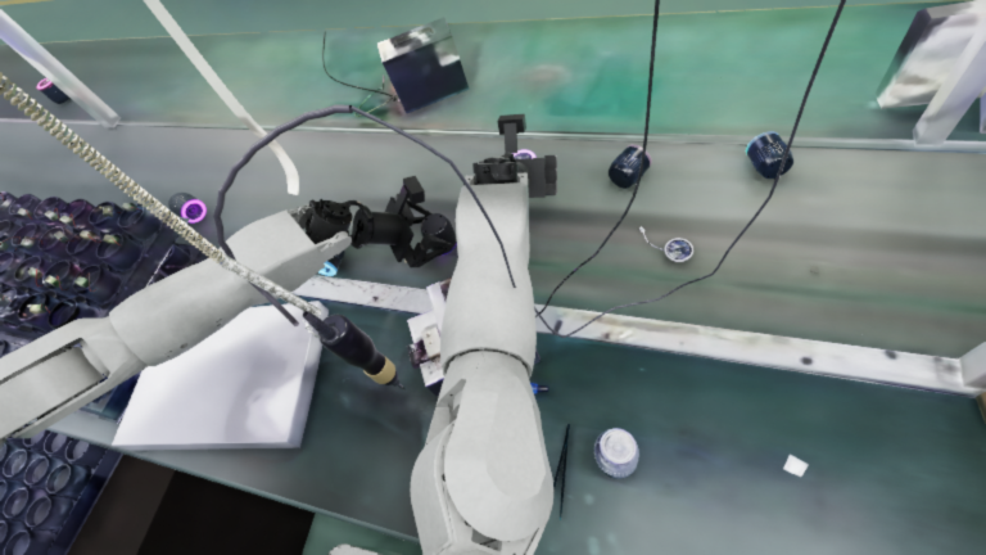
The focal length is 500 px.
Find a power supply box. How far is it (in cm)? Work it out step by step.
Pixel: (407, 66)
Edges: (390, 79), (458, 52)
Apparent size = sqrt((458 - 390)^2 + (79 - 52)^2) = 73 px
True size ≈ 16.2 cm
Depth = focal length * true size / apparent size = 500 * 16.2 / 73 = 111.0 cm
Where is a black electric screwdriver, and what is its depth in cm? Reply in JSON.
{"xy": [344, 346], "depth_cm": 58.1}
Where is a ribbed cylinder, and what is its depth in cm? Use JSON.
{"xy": [624, 446], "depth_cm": 65.9}
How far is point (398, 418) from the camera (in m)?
0.828
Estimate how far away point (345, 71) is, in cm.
135.2
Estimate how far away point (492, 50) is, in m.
1.254
